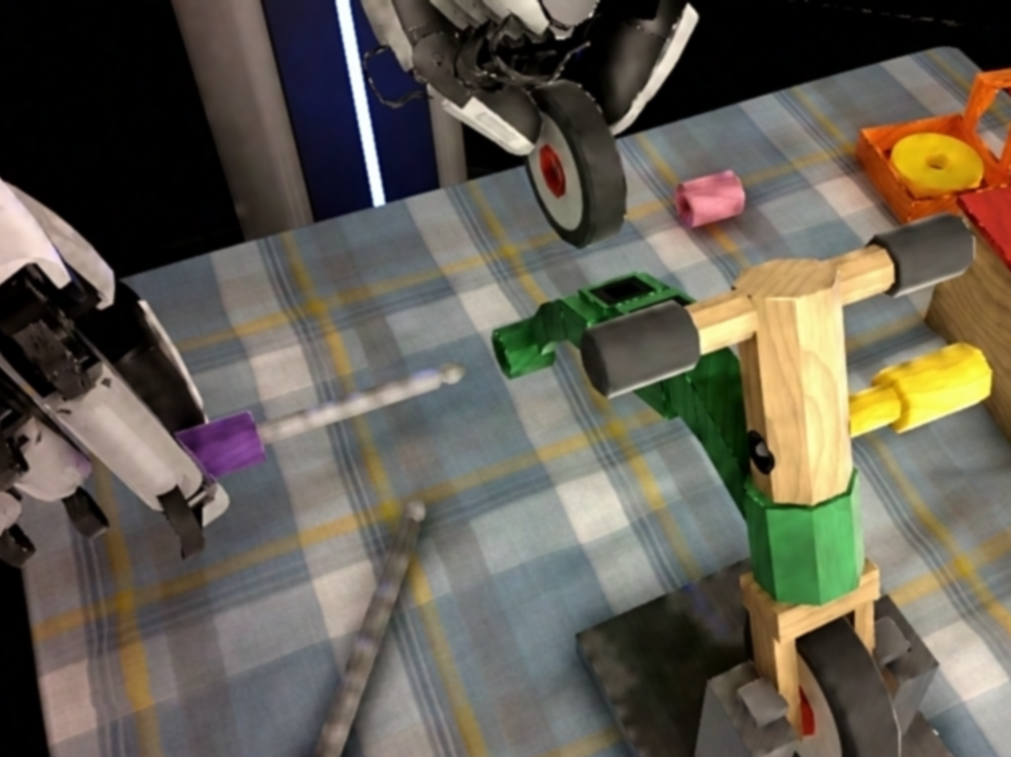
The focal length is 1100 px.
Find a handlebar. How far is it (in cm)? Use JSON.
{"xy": [666, 337], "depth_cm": 22.3}
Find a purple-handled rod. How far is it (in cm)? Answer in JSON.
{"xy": [222, 456], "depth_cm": 34.5}
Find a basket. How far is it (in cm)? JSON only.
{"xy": [980, 95], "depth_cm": 52.3}
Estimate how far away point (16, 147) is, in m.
1.692
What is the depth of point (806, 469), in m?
0.248
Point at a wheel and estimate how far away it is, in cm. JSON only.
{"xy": [563, 188], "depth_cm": 37.6}
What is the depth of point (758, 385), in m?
0.242
